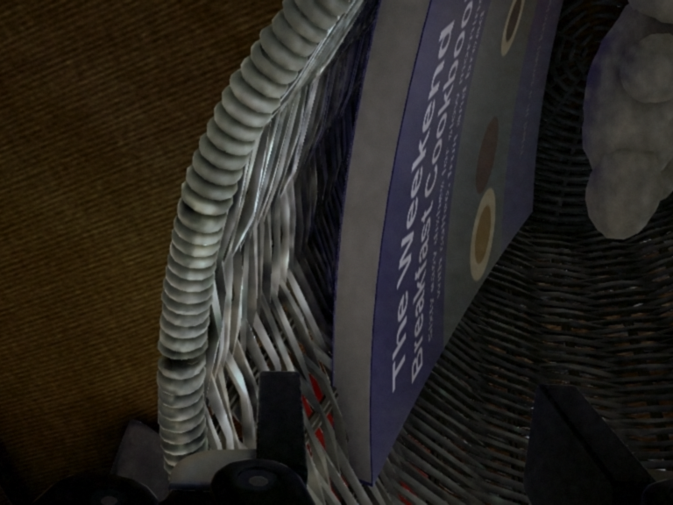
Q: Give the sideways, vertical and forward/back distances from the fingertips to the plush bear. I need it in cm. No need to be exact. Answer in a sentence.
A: To bring the fingertips to the plush bear, the gripper must move 12 cm right, 2 cm up and 20 cm forward.
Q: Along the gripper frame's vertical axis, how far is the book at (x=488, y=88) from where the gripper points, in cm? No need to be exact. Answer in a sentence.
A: To bring the jaws onto the book vertically in the wrist view, the gripper should travel 5 cm up.
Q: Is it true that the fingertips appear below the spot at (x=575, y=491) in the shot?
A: No.
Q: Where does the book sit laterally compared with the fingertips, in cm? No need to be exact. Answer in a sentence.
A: Laterally, the book lies away from the gripper tips by 5 cm right.
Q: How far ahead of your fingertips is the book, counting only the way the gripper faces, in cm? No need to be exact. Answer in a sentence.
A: Along the gripper's pointing direction, the book lies ahead of the fingertips by 17 cm.
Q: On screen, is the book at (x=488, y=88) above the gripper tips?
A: Yes.
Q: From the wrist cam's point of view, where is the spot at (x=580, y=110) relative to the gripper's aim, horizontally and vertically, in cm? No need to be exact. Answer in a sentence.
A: In the wrist camera view, aligning the jaws with the spot at (x=580, y=110) takes a move of 12 cm right and 3 cm up.
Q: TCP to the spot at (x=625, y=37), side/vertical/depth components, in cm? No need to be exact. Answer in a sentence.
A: Seen from the gripper's frame, the fingertips reach the spot at (x=625, y=37) by moving 11 cm right, 6 cm up and 20 cm forward.
